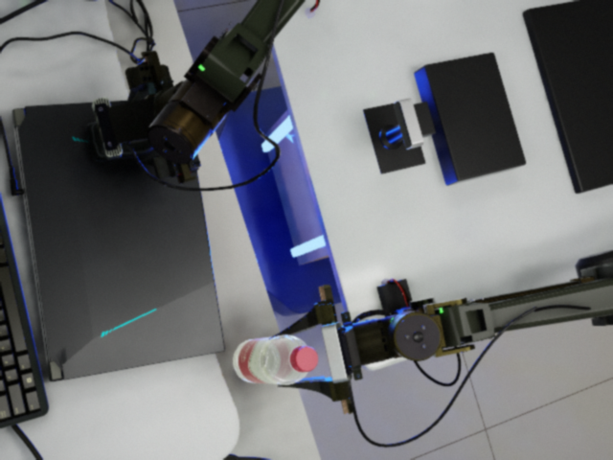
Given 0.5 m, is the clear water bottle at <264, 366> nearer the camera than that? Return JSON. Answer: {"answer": false}
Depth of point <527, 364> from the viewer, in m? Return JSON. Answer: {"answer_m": 2.37}
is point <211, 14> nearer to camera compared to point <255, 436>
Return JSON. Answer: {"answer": false}
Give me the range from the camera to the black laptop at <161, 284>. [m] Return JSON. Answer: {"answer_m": 1.22}
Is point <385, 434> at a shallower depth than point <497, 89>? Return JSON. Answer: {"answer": false}
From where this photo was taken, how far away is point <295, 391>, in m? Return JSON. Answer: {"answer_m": 1.35}
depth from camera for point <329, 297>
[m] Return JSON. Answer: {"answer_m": 1.21}
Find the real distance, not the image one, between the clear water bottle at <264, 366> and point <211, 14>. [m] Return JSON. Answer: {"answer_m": 1.25}
